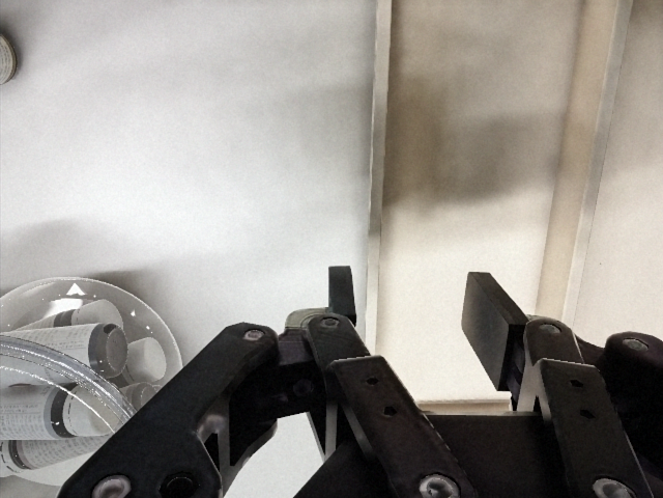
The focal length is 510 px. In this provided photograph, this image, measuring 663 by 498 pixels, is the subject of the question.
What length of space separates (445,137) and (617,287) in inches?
4.70

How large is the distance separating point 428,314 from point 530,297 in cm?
5.2

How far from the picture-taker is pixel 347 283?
15.1 cm

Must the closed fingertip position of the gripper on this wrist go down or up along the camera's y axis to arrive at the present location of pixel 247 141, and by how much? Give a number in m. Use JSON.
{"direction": "up", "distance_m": 0.063}

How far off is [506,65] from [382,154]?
2.72 inches

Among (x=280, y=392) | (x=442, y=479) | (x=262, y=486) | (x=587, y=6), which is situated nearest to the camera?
(x=442, y=479)

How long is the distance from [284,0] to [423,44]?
60 millimetres

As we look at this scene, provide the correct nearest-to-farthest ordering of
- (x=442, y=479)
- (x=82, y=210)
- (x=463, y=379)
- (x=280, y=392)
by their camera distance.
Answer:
(x=442, y=479)
(x=280, y=392)
(x=82, y=210)
(x=463, y=379)

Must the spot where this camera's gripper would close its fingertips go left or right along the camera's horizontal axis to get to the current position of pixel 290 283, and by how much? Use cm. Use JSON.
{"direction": "left", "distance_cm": 4.6}

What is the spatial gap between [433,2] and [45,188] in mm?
189

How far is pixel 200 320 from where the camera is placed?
256mm

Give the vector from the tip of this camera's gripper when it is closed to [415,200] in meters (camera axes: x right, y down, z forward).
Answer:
(0.014, -0.038, 0.064)

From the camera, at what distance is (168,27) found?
210mm

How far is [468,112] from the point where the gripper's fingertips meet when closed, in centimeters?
9.7

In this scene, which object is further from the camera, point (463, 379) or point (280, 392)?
point (463, 379)

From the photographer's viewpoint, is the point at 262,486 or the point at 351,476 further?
the point at 262,486

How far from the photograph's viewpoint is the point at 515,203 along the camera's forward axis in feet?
0.780

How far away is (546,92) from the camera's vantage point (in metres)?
0.221

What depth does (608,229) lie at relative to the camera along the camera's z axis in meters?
0.244

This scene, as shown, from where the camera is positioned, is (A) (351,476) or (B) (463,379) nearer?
(A) (351,476)

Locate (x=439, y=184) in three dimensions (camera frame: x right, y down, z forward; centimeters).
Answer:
(5.0, -3.0, 23.4)

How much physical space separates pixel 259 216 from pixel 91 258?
8.4 cm

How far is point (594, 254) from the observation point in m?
0.248

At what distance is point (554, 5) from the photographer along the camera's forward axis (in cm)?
20.9

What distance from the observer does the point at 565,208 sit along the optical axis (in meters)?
0.227

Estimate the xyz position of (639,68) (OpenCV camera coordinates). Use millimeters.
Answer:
(133, -78, 219)

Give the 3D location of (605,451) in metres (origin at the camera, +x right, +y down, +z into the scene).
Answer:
(0.044, 0.032, 0.081)
